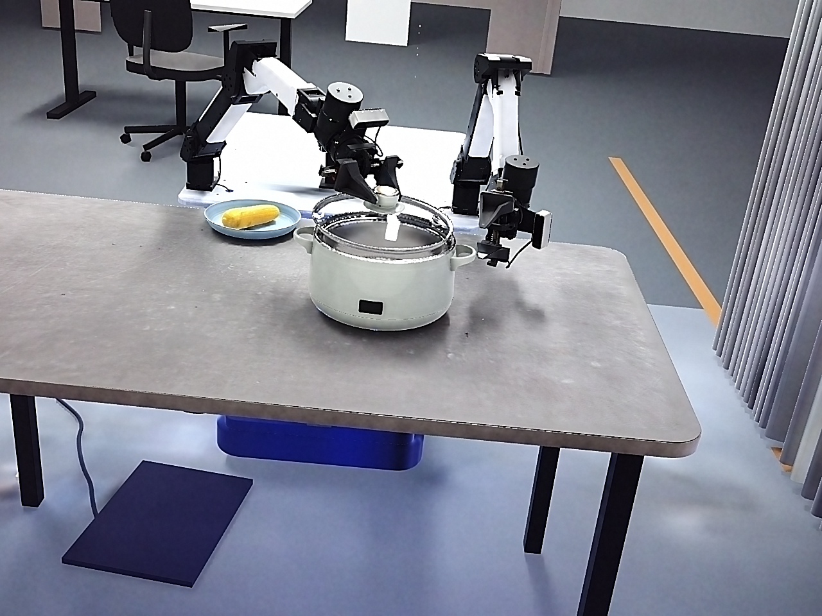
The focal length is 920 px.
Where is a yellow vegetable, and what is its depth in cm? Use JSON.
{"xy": [244, 217], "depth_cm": 184.9}
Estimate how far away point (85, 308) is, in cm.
148.8
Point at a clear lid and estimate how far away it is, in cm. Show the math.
Pixel: (404, 224)
Endpoints: (313, 220), (450, 220)
Apparent size = 450 − 313 = 137 px
Real size ≈ 23.5 cm
Distance = focal length × real size / apparent size = 920 × 23.5 / 137 = 157.8 cm
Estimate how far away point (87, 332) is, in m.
1.414
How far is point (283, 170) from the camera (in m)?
2.229
